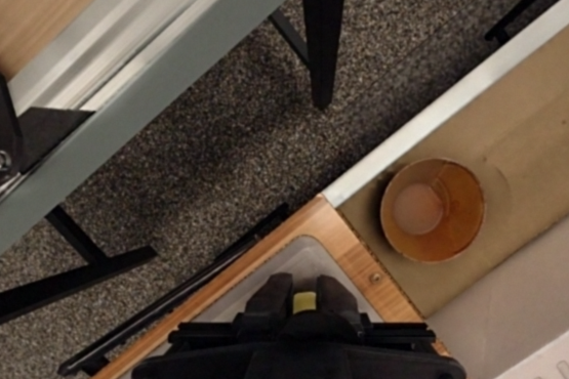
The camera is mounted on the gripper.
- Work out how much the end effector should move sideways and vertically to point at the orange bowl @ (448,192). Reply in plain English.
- Move 124 millimeters to the right and 54 millimeters up.
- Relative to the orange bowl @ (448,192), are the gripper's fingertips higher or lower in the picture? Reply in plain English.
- In the picture, the gripper's fingertips appear lower than the orange bowl @ (448,192).
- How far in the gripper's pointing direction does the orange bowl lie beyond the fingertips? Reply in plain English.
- About 101 millimeters.
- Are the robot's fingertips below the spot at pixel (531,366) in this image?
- No.
